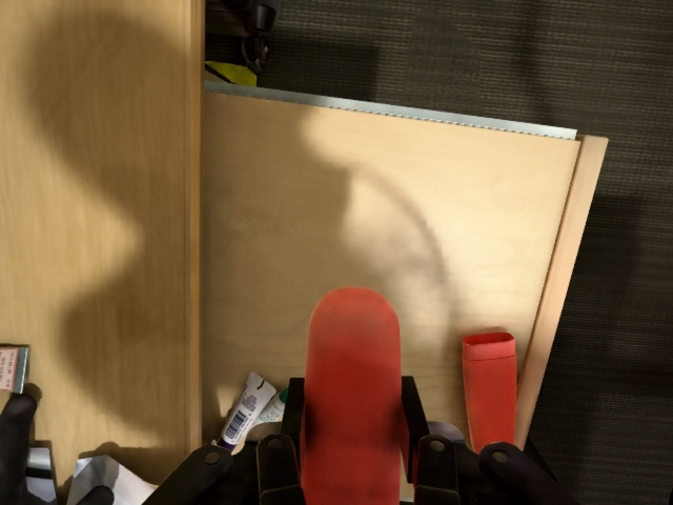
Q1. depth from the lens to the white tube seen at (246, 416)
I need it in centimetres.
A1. roughly 35.4cm

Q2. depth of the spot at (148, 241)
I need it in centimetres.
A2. roughly 25.7cm

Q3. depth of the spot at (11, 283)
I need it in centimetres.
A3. roughly 26.4cm

